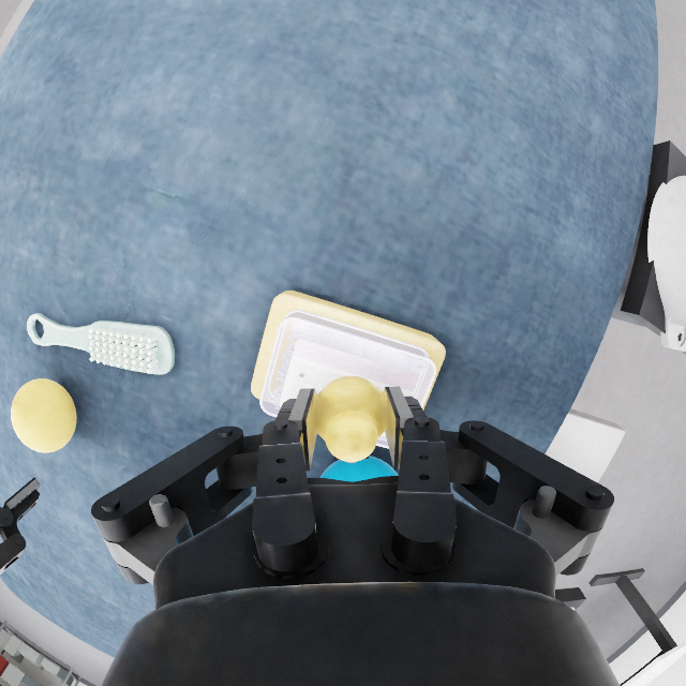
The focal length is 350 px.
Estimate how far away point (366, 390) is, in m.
0.141
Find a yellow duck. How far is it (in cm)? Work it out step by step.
Position in the image: (355, 411)
Edge pixels: (350, 375), (350, 462)
Apparent size = 462 - 375 = 87 px
Real size ≈ 3.6 cm
Distance = focal length · real size / apparent size = 350 · 3.6 / 87 = 14.5 cm
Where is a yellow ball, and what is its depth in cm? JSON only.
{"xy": [49, 414], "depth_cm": 20.1}
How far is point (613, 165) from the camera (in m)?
0.199
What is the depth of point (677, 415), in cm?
107.2
